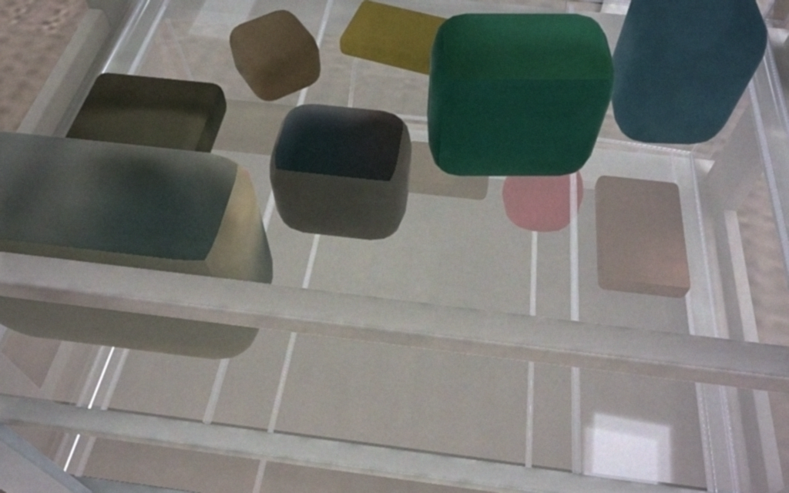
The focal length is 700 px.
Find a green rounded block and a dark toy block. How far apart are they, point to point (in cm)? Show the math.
Green rounded block: pixel (483, 85), depth ≈ 14.7 cm
Dark toy block: pixel (357, 152), depth ≈ 14.5 cm
Offset across the image ≈ 3.0 cm
Depth offset = 14.7 − 14.5 = 0.2 cm
Distance = √(offset across the image² + depth offset²) = √(3.0² + 0.2²) = 3.0 cm
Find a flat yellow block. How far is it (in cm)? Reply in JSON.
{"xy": [377, 21], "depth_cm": 19.9}
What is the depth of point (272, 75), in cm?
17.9
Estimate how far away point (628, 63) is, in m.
0.167
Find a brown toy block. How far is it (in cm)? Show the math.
Position in the image: (260, 54)
Edges: (237, 70), (314, 38)
Apparent size = √((314 − 237)² + (70 − 38)²) = 83 px
Real size ≈ 2.3 cm
Depth = focal length × real size ÷ apparent size = 700 × 2.3 ÷ 83 = 19.4 cm
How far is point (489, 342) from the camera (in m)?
0.087
